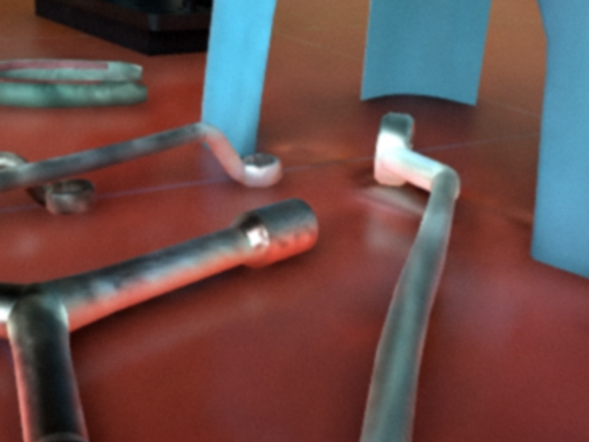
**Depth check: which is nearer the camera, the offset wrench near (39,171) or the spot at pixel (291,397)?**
the spot at pixel (291,397)

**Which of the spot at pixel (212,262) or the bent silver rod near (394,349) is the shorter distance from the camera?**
the bent silver rod near (394,349)

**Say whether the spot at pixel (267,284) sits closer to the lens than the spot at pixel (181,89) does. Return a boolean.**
true

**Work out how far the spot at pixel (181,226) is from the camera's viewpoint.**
275 millimeters

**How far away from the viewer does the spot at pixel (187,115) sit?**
407 millimeters

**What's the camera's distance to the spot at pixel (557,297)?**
244 millimeters

